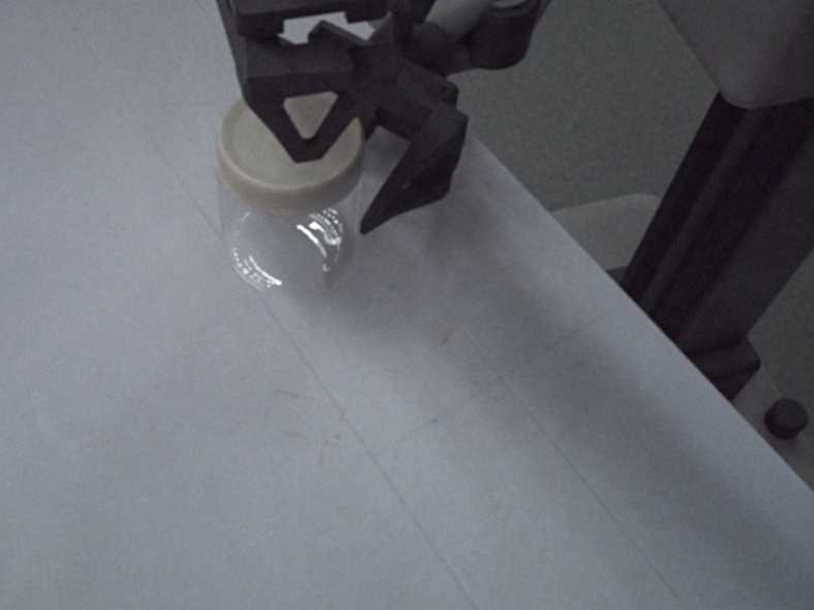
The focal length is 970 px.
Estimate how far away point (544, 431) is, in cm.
55.4
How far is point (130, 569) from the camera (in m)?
0.49
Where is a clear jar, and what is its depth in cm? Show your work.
Pixel: (267, 266)
Endpoints: (222, 233), (356, 235)
Size in pixels = sqrt((356 - 222)^2 + (235 - 233)^2) = 134 px
Actual size ≈ 7.9 cm
Distance from the camera = focal length * actual size / size in pixels = 970 * 7.9 / 134 = 57.2 cm
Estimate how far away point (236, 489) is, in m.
0.52
